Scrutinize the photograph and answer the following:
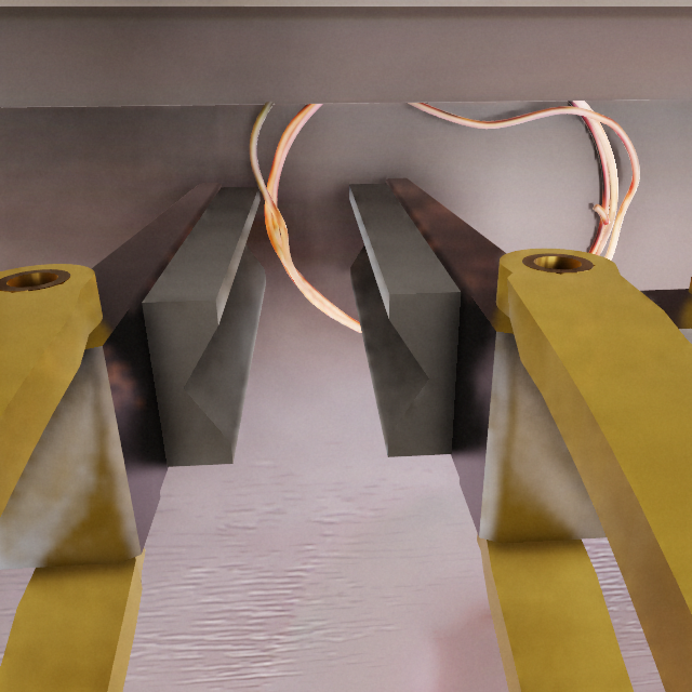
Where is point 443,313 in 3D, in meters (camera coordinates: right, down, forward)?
(0.010, -0.003, 0.067)

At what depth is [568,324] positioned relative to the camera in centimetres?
4.3

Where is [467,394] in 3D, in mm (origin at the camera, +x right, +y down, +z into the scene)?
(12, 5, 65)

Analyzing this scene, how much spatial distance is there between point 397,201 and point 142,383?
6.2 centimetres

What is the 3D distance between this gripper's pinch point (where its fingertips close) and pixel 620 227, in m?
0.067

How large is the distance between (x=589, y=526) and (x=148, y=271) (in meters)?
0.054

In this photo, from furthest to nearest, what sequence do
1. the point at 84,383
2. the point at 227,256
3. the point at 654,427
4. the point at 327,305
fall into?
1. the point at 327,305
2. the point at 227,256
3. the point at 84,383
4. the point at 654,427

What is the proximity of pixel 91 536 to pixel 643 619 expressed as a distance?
0.163 feet

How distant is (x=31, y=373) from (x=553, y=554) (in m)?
0.049

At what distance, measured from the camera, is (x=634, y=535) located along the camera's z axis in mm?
26

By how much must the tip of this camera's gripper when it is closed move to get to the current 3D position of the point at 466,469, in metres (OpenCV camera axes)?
(0.021, 0.035, -0.063)

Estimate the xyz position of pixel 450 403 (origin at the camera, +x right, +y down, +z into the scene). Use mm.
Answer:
(12, 7, 72)

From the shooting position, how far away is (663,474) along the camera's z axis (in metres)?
0.027

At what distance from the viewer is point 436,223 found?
0.300 ft

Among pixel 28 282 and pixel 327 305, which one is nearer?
pixel 28 282

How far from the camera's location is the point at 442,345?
0.069 m

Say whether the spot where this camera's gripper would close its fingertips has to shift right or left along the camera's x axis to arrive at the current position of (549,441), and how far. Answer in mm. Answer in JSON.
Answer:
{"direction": "right", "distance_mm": 26}

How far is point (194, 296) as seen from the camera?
0.067m

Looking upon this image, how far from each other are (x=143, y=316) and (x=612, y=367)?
4.6cm

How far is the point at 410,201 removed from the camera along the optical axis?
0.348ft

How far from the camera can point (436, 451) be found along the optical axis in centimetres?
7.4

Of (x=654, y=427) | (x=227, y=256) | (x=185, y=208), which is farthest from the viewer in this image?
(x=185, y=208)

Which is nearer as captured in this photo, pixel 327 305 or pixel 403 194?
pixel 403 194

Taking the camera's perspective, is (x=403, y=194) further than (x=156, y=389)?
Yes

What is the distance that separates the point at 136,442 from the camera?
0.061m
